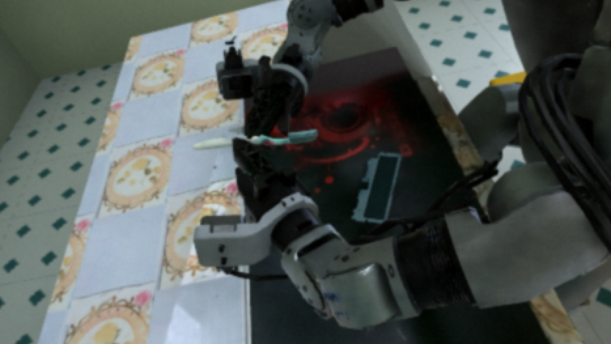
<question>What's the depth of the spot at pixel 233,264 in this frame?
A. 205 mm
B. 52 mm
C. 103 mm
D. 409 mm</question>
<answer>D</answer>
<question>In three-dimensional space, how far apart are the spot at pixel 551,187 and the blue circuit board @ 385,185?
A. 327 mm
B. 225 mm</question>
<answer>A</answer>
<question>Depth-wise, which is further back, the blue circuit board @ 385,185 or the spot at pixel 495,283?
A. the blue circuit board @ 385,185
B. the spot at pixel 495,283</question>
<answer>A</answer>
